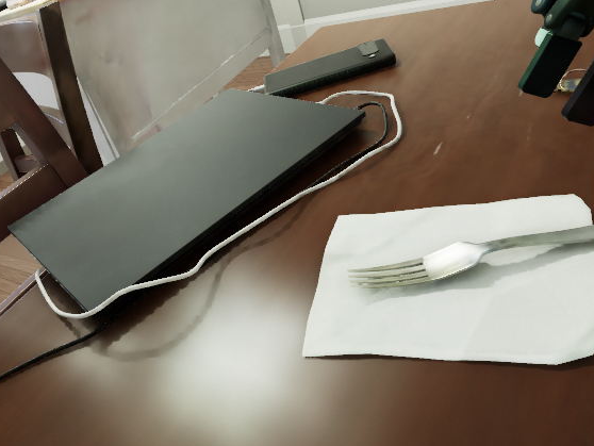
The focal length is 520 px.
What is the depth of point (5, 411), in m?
0.374
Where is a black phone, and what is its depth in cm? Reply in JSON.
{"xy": [361, 63], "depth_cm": 64.2}
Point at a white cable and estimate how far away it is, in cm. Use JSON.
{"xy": [344, 171], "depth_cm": 47.1}
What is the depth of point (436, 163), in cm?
44.2
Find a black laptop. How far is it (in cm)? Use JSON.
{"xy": [240, 136], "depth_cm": 56.0}
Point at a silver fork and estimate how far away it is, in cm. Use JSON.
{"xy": [433, 262], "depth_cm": 34.1}
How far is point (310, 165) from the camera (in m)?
0.510
